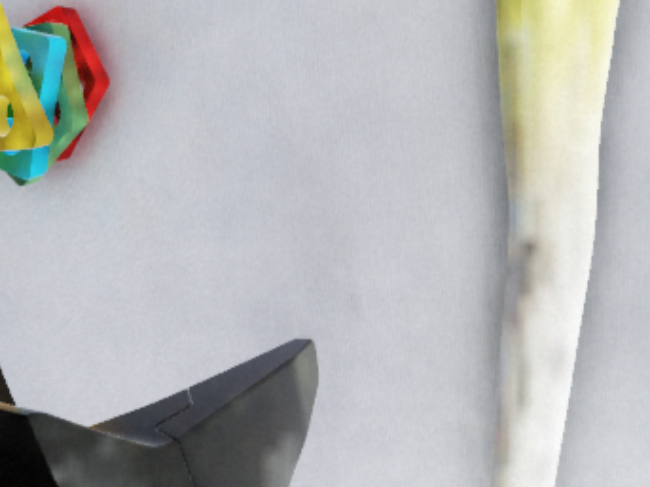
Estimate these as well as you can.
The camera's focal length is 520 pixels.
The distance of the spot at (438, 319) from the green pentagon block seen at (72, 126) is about 12.7 centimeters.
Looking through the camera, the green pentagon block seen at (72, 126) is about 14.5 centimeters away.
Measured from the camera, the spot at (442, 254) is 14.5 centimeters away.
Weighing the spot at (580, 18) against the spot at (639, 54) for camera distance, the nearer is the spot at (580, 18).
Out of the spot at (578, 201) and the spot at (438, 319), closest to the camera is the spot at (578, 201).
